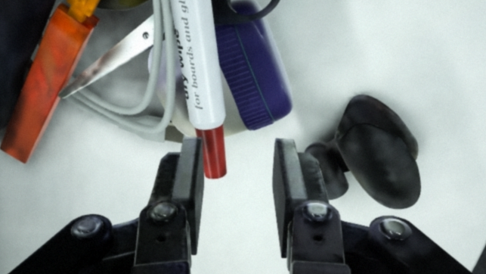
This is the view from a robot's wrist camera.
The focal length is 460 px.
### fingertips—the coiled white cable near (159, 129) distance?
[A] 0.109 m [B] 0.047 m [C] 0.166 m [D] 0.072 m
A

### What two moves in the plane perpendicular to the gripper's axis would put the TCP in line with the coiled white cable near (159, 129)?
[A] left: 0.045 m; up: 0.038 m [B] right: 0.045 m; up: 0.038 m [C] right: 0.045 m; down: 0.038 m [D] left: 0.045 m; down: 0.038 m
D

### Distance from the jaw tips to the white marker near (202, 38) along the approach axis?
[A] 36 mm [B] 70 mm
B

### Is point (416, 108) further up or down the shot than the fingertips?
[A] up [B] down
A

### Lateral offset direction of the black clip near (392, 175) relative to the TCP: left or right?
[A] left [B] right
B

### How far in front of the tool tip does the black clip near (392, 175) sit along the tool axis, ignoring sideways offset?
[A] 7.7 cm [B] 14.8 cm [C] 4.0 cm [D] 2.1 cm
A

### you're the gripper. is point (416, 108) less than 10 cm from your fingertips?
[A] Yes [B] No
B

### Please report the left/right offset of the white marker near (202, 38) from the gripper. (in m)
Left: 0.017 m.

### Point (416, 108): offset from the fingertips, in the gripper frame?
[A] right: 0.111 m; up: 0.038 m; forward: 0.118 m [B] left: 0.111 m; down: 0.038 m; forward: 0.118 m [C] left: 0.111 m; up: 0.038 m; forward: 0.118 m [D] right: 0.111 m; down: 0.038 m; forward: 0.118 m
D

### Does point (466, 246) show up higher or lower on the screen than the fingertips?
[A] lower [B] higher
A

